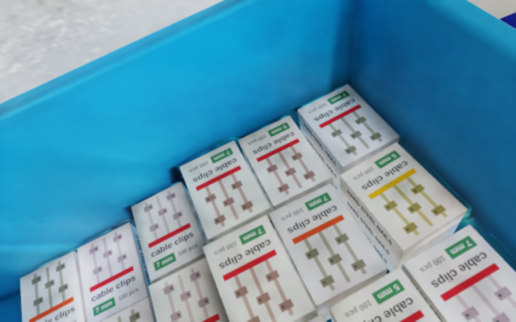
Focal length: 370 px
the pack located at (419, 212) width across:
3.6 inches
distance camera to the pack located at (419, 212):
12.6 inches
